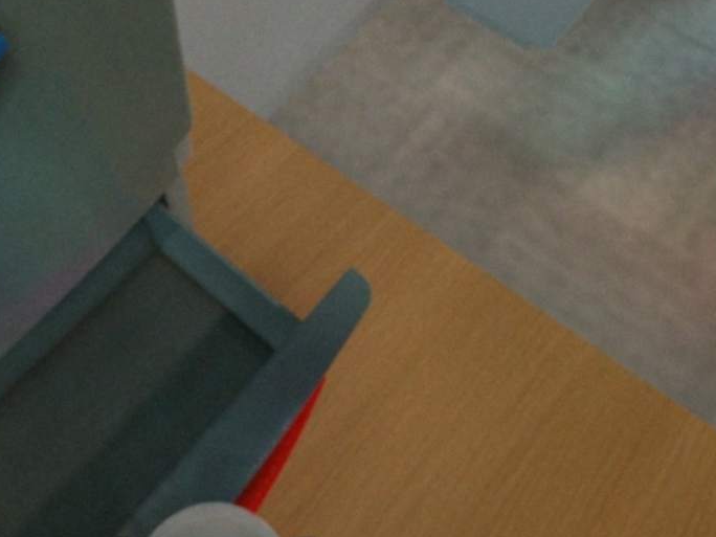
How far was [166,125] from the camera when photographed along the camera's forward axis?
0.671 feet

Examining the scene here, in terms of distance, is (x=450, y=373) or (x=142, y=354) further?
(x=450, y=373)

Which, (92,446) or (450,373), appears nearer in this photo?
(92,446)

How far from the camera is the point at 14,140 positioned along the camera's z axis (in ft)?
0.40

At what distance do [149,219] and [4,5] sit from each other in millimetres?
253

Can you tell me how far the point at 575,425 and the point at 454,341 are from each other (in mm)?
136

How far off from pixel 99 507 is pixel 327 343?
10.61 inches

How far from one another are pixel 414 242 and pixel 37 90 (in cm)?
42.9

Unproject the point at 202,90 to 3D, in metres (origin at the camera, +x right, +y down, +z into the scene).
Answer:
(-0.210, -0.235, 0.523)

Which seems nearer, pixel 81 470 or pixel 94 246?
pixel 94 246

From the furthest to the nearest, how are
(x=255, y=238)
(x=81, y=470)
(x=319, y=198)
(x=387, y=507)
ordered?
(x=319, y=198) > (x=255, y=238) > (x=387, y=507) > (x=81, y=470)

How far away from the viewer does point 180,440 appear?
13.37 inches

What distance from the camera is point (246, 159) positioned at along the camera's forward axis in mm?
501

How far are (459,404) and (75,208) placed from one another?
403mm

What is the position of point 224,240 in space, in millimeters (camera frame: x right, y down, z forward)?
(-158, -33, 453)

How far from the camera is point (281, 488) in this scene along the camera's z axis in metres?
0.38

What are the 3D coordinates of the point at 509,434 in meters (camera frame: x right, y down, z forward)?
(0.136, 0.168, 0.460)

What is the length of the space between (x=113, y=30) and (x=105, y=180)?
0.221 ft

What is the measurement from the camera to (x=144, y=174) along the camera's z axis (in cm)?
20.8

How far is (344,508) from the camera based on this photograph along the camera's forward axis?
386 mm

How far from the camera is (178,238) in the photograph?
12.57 inches

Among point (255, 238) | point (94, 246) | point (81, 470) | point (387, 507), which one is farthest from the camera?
point (255, 238)

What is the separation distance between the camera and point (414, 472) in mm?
418
